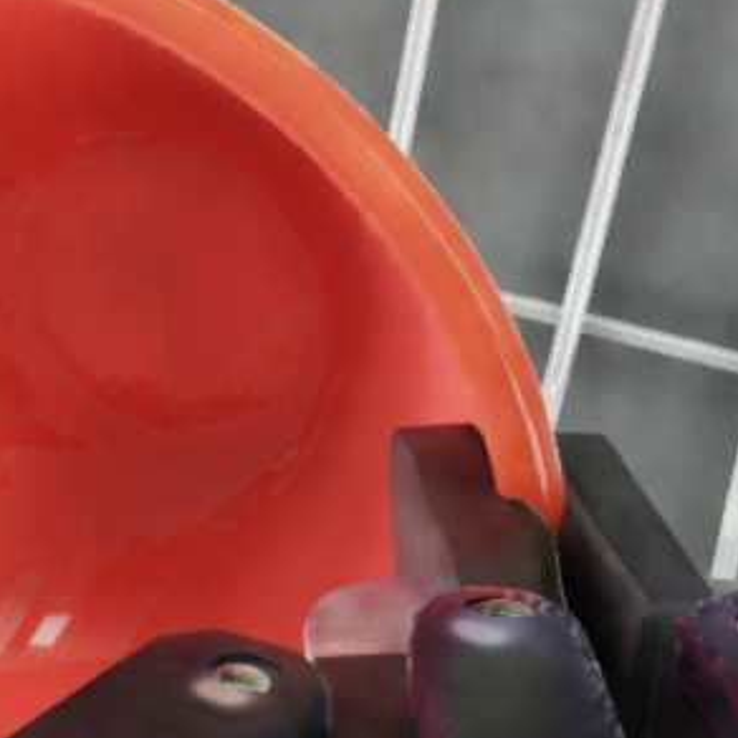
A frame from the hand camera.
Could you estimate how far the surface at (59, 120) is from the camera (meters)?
0.201 meters
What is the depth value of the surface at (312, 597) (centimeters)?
20.4 centimeters
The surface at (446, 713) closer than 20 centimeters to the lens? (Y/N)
Y
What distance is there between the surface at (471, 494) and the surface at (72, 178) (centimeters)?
7.7 centimeters
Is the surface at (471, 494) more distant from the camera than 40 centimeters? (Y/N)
N
